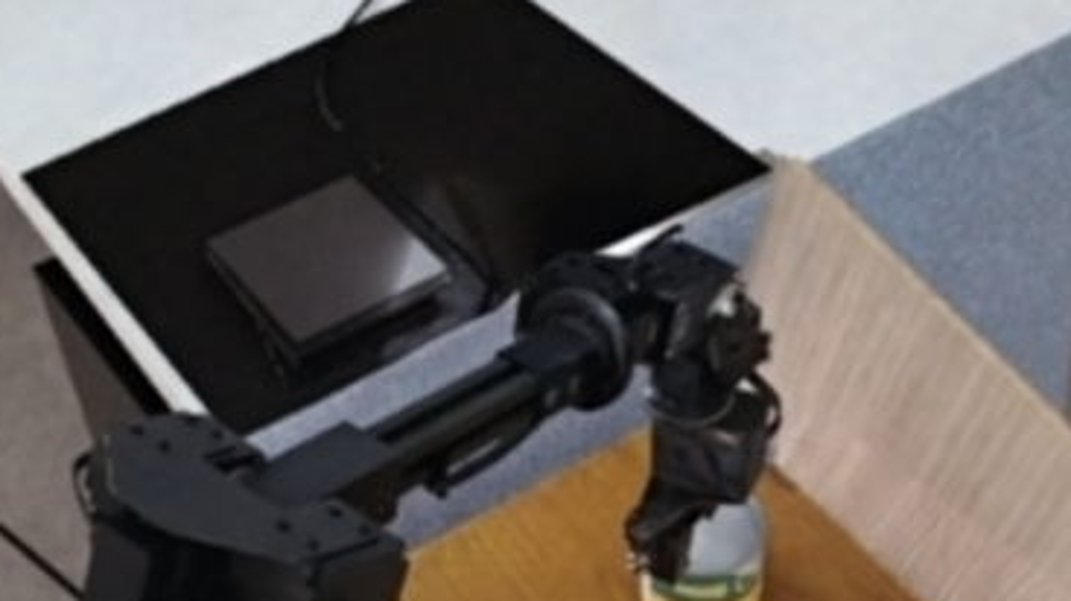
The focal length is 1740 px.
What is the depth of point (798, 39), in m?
1.262
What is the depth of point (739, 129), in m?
1.198
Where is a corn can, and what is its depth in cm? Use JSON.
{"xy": [736, 596], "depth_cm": 91.3}
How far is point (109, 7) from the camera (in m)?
1.356
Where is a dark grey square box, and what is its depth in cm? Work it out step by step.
Location: (328, 307)
Opposite edges: (254, 312), (416, 237)
Apparent span = sqrt((416 - 254)^2 + (312 - 237)^2) = 179 px
Real span ≈ 11.7 cm
Distance from the camera = focal length * real span / apparent span = 1740 * 11.7 / 179 = 113.7 cm
